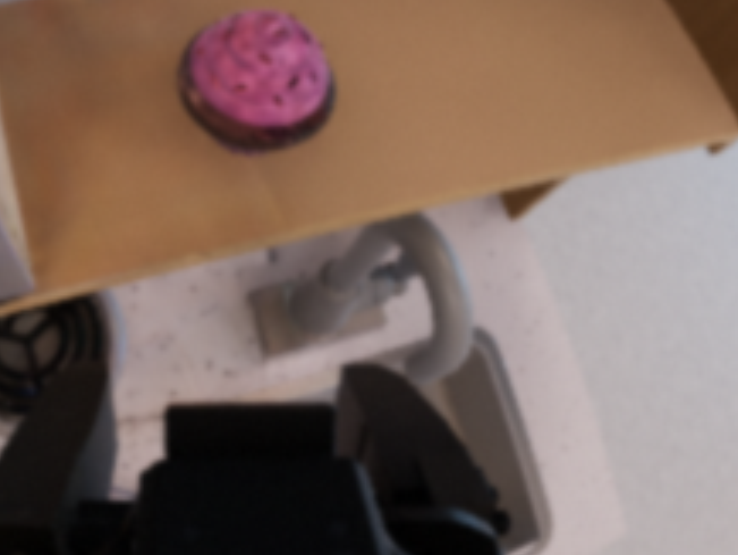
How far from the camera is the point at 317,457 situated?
3.04 inches

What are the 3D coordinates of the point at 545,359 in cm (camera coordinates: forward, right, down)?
(52.3, 14.6, 6.4)

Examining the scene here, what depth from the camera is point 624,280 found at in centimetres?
137.7

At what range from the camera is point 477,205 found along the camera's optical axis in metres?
0.549

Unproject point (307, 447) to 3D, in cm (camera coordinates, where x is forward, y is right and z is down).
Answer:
(8.1, -0.7, 2.1)

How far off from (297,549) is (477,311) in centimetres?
46.1

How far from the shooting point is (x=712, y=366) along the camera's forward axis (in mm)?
1400

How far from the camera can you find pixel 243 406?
0.260ft

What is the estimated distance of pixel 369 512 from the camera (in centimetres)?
7.1

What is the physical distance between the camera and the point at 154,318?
0.430m

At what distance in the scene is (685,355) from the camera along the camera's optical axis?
1377mm
